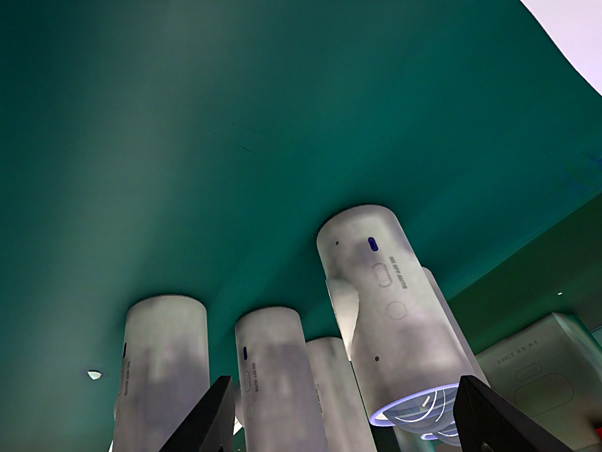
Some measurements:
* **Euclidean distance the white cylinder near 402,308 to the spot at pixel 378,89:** 9 centimeters.
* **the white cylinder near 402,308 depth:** 16 centimeters.
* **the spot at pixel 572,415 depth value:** 36 centimeters.
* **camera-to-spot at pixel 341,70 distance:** 14 centimeters.
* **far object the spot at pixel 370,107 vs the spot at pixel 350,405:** The spot at pixel 350,405.
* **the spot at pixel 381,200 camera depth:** 20 centimeters.
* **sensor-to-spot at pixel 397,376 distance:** 14 centimeters.
